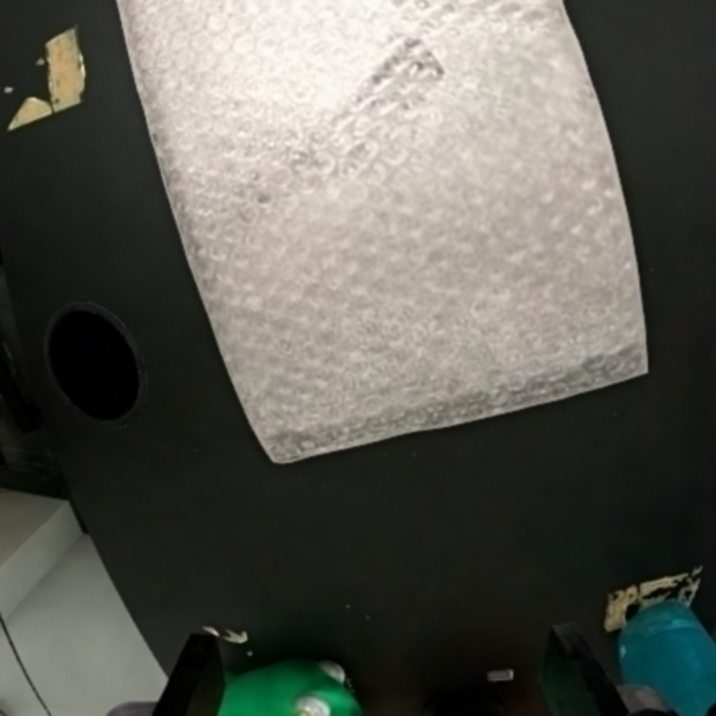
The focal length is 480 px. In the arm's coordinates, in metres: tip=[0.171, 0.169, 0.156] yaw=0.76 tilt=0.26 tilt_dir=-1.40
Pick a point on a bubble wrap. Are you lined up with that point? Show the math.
Bubble wrap: pixel (304, 148)
Going straight down, the gripper lands at: (408, 427)
Offset right in the image ≈ -0.050 m
Offset up in the image ≈ 0.136 m
Image right, in the arm's axes = (cos(yaw), sin(yaw)) = (cos(0.76), sin(0.76)) = (0.725, 0.689)
Image up, in the arm's axes = (-sin(yaw), cos(yaw)) = (-0.689, 0.725)
Move = offset right × image right + offset up × image up = -0.050 × (0.725, 0.689) + 0.136 × (-0.689, 0.725) = (-0.130, 0.064) m
Target = tip + move = (0.171, 0.169) + (-0.130, 0.064) = (0.041, 0.233) m
Distance to move = √((-0.130)² + 0.064²) = 0.145 m
Lined up (within 0.02 m)? 0.145 ≥ 0.02, so no
